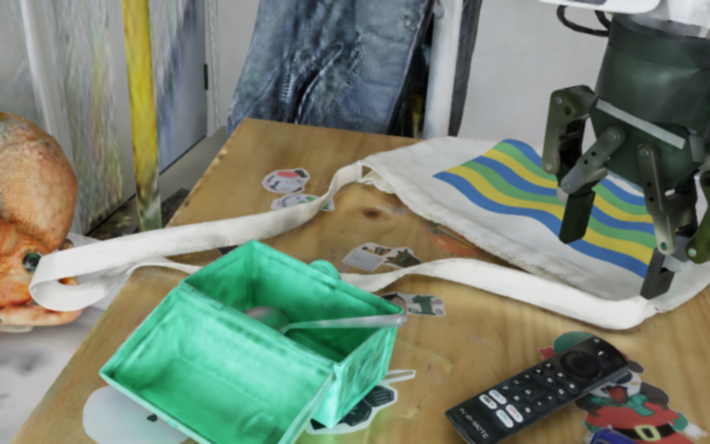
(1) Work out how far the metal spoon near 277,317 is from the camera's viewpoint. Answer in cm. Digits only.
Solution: 56.7
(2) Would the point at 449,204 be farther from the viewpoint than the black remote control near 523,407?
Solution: Yes
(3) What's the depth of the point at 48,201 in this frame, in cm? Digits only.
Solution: 132.5
